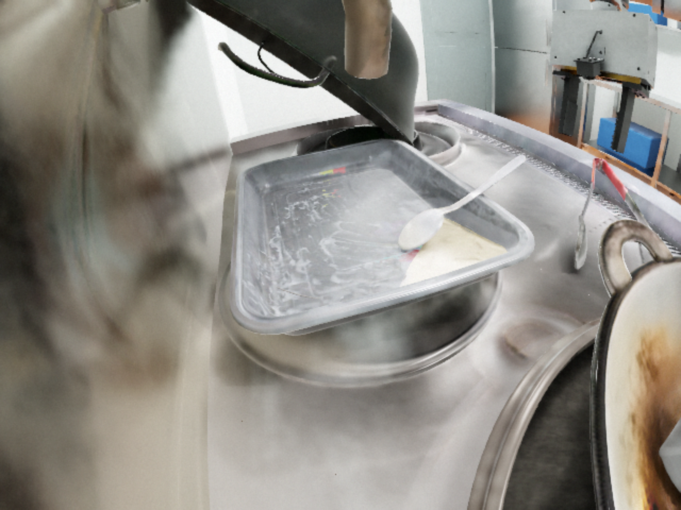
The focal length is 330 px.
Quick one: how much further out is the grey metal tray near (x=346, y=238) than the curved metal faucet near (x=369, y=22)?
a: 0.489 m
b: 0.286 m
b
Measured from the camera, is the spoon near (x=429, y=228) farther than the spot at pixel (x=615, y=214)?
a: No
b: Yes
a
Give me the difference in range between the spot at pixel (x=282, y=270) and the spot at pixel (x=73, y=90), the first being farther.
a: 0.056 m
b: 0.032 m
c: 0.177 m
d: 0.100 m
c
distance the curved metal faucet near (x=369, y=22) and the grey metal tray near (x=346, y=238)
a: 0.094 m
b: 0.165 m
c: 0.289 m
c
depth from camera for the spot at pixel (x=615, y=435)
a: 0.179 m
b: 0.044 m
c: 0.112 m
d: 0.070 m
c
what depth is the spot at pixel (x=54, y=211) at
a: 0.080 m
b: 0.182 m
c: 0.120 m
c
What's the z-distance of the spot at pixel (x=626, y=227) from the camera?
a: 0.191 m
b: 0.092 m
a
